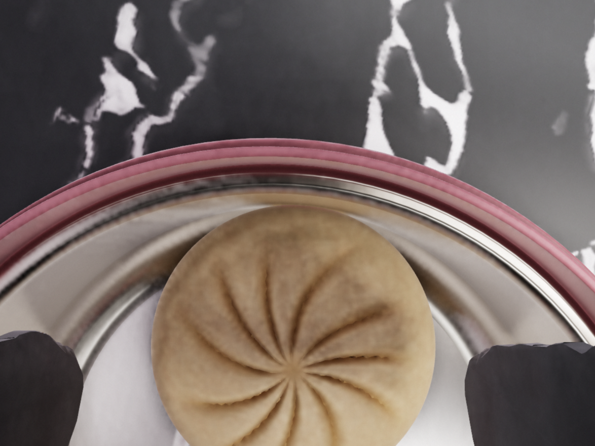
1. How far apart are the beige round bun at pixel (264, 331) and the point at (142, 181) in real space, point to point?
They're about 3.6 cm apart.
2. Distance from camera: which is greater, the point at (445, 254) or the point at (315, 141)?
The point at (445, 254) is further away.
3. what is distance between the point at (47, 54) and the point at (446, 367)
approx 12.2 cm
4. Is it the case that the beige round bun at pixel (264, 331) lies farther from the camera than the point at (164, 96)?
no
